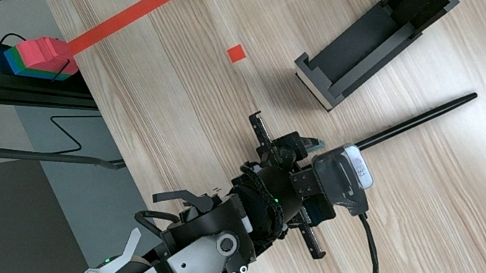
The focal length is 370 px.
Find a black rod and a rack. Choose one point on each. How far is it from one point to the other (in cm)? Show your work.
Black rod: at (422, 120), depth ~ 45.4 cm
Rack: at (391, 19), depth ~ 46.3 cm
Offset across the image ~ 13.0 cm
Depth offset = 46.3 - 45.4 = 0.9 cm
Total distance = sqrt(offset across the image**2 + depth offset**2) = sqrt(13.0**2 + 0.9**2) = 13.0 cm
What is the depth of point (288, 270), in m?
0.50
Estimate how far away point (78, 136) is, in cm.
106.2
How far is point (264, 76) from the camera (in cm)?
49.1
